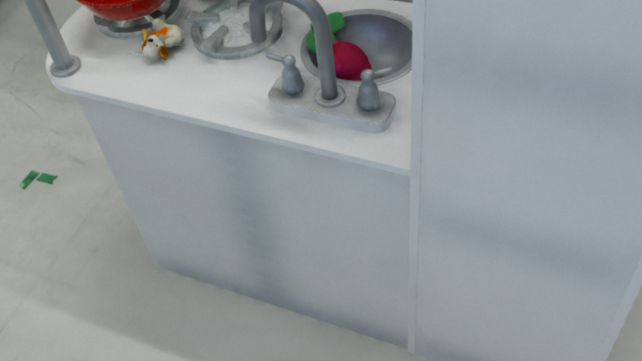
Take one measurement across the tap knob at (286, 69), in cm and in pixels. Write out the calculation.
Physical size: about 5.3 cm
Endpoints: (279, 55), (298, 94)
Size in pixels = sqrt((298 - 279)^2 + (94 - 55)^2) = 43 px
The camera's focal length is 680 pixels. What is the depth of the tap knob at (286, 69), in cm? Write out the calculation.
Distance = focal length * physical size / size in pixels = 680 * 5.3 / 43 = 83.8 cm
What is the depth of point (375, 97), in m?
0.78
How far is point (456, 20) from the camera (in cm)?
58.4
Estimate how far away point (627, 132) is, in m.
0.59
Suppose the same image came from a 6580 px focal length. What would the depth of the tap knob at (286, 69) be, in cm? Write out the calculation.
Distance = focal length * physical size / size in pixels = 6580 * 5.3 / 43 = 811.0 cm
